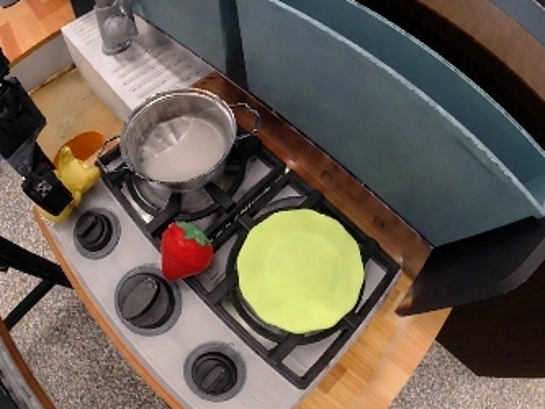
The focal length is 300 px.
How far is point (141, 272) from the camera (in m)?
0.221
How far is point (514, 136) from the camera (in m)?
0.140
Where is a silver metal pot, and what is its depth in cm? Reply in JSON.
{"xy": [154, 136], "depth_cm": 26.0}
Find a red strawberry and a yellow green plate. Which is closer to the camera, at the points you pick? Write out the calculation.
Red strawberry: pixel (189, 256), depth ~ 19.0 cm
Yellow green plate: pixel (305, 270), depth ~ 21.4 cm
Compare the depths: 19.0 < 21.4
Answer: red strawberry
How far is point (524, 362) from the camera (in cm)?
44.0
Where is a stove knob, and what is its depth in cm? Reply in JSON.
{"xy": [216, 365], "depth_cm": 17.9}
